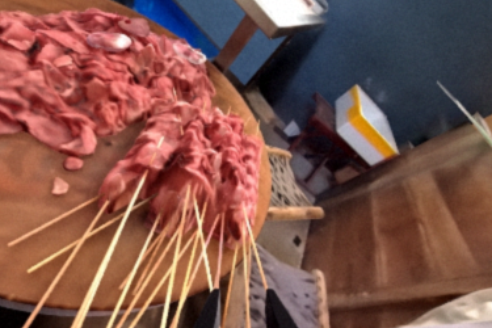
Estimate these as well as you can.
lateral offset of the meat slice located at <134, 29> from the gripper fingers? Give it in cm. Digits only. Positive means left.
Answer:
13.0
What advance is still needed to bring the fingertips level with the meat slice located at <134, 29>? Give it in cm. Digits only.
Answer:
26.2
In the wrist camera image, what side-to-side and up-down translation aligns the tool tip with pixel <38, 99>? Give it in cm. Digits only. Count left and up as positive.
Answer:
18.8, 7.6
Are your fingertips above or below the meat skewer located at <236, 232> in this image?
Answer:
below
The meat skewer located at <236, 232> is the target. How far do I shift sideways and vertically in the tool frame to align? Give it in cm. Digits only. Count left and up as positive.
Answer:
0.1, -5.7
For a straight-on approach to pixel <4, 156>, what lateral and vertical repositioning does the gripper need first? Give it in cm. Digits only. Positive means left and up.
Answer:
19.7, 3.2
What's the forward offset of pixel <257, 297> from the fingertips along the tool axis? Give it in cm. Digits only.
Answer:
22.8
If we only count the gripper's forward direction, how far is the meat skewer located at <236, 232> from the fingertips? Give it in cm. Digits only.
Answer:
12.5
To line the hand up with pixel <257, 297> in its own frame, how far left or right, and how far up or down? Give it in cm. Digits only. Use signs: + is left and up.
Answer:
-3.9, -26.8
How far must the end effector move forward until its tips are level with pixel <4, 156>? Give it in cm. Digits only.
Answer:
10.9
